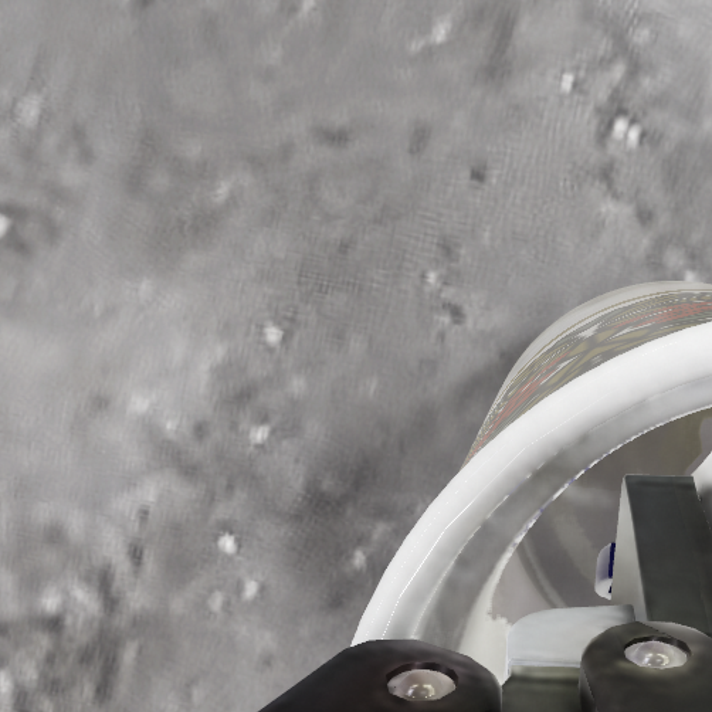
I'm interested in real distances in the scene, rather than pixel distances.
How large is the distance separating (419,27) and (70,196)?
67 millimetres

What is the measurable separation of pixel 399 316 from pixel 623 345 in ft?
0.398

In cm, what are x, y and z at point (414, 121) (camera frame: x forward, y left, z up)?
(27.9, -1.0, 4.0)

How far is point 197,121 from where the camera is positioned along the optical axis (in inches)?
11.12

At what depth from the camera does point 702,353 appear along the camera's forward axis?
13.3 centimetres

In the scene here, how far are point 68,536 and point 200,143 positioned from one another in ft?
0.242

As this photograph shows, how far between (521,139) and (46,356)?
0.091 meters

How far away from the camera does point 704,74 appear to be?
0.898ft

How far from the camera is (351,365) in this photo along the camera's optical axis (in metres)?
0.286

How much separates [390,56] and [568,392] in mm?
153

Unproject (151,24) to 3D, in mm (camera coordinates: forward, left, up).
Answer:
(281, 35, 57)

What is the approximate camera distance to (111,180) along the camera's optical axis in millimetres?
285

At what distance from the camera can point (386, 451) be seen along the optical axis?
0.288 metres

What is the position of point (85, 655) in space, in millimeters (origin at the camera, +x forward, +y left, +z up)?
(298, 48, -53)

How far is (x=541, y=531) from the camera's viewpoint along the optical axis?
272 millimetres

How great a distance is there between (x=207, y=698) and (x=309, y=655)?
20 millimetres

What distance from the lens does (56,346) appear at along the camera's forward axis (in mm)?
290

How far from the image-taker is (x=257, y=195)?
0.283 meters
